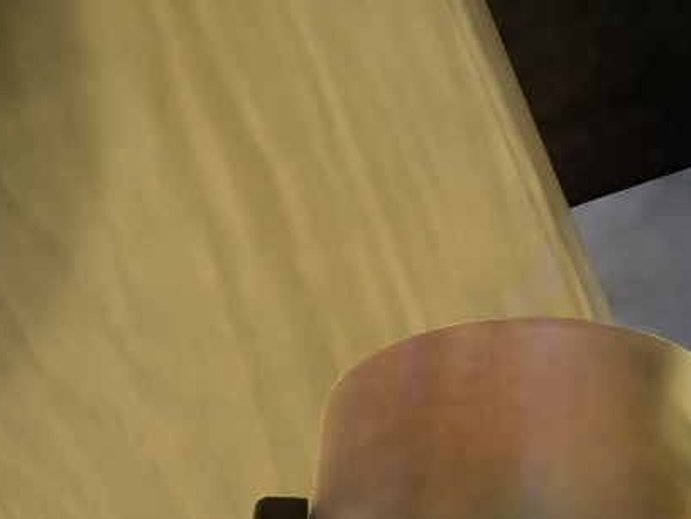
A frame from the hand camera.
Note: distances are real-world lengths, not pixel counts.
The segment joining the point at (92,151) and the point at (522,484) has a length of 5.7 in.
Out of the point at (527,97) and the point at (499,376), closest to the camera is the point at (499,376).
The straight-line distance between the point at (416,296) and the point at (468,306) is 0.4 in.
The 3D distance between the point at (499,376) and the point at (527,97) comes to 33.3 in.
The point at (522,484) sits 5.4 in from the camera.
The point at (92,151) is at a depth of 10.0 in.
